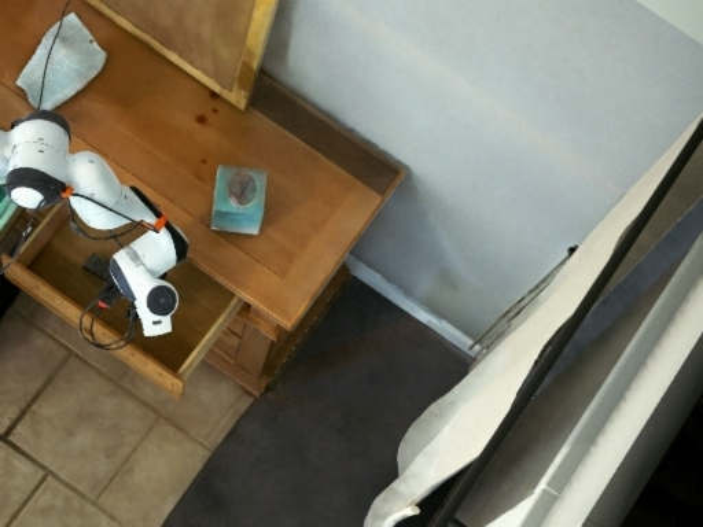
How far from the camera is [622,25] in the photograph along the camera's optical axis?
2.955 meters

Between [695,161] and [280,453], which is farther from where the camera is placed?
[280,453]

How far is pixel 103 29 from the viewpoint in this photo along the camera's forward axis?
13.072ft

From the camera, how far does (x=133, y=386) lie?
15.126ft

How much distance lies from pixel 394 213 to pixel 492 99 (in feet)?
2.818

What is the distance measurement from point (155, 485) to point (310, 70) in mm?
1330

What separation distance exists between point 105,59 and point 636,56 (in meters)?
1.462

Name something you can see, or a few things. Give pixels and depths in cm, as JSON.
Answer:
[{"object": "teal tissue box", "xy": [236, 192], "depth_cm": 377.2}]

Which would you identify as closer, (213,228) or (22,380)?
(213,228)

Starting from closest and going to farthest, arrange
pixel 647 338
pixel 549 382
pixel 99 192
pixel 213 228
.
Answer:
1. pixel 647 338
2. pixel 99 192
3. pixel 213 228
4. pixel 549 382

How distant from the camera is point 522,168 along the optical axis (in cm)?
364.1

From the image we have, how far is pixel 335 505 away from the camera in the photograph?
4577mm

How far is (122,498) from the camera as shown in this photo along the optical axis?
4509 millimetres

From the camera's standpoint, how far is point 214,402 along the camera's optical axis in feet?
15.182

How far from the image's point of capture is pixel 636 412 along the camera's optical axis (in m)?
2.354

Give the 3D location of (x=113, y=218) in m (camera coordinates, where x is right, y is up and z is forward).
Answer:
(-0.499, 0.093, 3.437)

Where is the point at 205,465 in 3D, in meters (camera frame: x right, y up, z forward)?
(-0.407, -0.563, 4.561)

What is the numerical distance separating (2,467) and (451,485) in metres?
1.249
